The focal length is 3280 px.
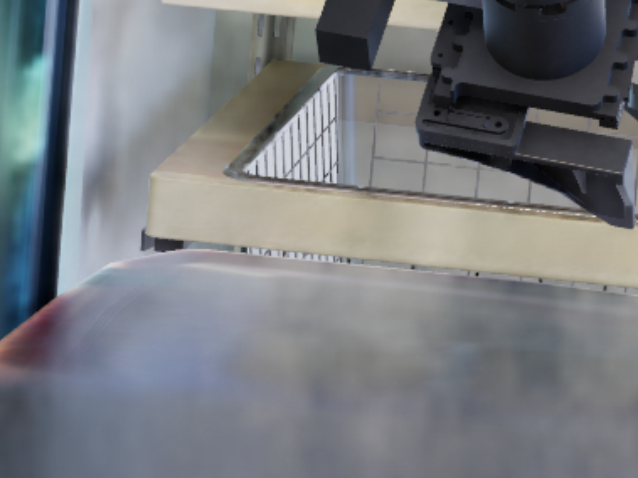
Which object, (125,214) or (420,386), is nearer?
(420,386)

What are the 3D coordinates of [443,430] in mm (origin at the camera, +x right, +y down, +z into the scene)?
(35, 53, 916)

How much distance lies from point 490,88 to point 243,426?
647mm

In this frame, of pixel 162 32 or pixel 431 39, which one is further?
pixel 431 39

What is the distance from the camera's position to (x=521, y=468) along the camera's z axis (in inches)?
34.89

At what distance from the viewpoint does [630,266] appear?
1739 mm

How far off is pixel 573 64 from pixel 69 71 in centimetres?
53.4

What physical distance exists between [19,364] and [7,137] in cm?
10.6

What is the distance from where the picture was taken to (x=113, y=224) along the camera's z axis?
6.338 ft

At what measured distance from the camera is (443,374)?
3.196 feet

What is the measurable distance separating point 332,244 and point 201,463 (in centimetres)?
89.6

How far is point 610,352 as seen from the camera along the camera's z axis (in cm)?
101.7

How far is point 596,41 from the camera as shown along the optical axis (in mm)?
1525

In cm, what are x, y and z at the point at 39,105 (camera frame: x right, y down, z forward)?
(-8.7, -4.2, 102.1)

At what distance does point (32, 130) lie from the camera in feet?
3.353

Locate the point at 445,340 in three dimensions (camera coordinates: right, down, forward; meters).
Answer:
(0.039, 0.031, 1.012)

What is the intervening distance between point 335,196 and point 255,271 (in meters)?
0.673

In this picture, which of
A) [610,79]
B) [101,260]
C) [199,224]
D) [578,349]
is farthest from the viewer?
[101,260]

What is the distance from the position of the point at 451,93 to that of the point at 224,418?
640 mm

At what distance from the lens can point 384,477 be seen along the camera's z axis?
0.868m

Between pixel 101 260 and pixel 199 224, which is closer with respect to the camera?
pixel 199 224

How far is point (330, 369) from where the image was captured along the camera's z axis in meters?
0.966

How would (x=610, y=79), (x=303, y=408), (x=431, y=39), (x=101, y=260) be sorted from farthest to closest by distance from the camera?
(x=431, y=39), (x=101, y=260), (x=610, y=79), (x=303, y=408)
